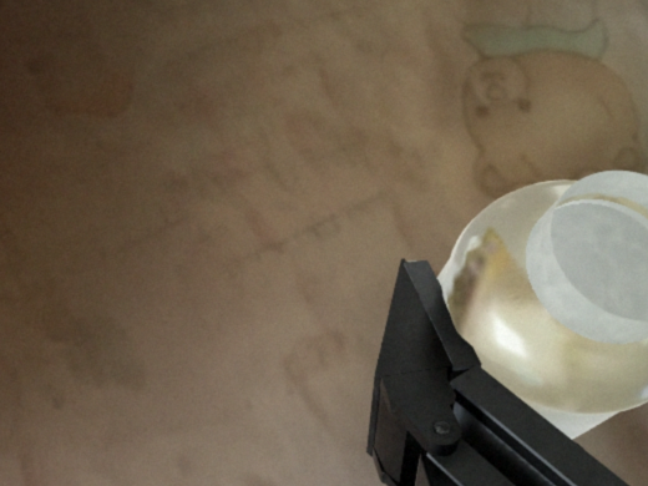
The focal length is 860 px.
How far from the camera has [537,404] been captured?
0.621 ft

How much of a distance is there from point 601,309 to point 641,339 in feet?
0.062

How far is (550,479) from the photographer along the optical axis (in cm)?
16.4

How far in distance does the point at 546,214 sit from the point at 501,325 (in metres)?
0.025

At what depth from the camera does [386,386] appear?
17.7cm

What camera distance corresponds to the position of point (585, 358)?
0.177 m

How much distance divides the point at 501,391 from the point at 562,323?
0.74 inches

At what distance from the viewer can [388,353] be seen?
0.185 m

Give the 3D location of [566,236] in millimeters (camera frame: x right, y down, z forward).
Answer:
(64, -2, 225)

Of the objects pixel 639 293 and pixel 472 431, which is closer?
pixel 472 431

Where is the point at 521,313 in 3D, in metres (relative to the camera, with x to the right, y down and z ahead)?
(0.041, 0.015, 0.179)

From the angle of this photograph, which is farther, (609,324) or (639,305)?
(639,305)

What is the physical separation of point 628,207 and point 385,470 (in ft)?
0.257

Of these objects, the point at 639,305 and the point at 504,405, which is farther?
the point at 639,305

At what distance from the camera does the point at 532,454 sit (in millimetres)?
165

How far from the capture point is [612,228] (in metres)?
0.214

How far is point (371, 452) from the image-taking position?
0.194 metres
